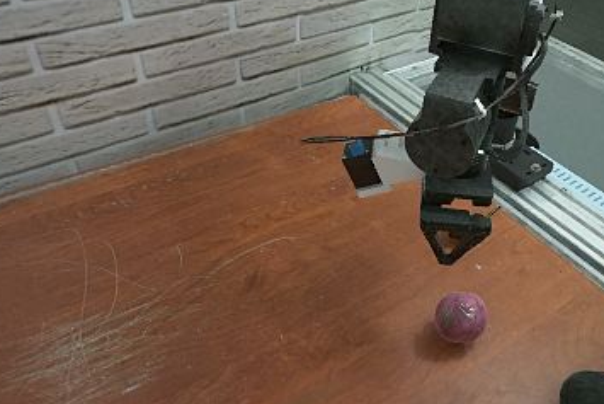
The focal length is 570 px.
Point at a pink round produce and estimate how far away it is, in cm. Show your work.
Location: (451, 319)
Endpoints: (434, 315), (487, 320)
Size in pixels = sqrt((487 - 434)^2 + (320 - 315)^2) = 53 px
Actual size ≈ 5.6 cm
Distance = focal length * actual size / size in pixels = 570 * 5.6 / 53 = 60.2 cm
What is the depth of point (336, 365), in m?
0.58
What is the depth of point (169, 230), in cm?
71.5
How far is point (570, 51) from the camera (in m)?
1.22
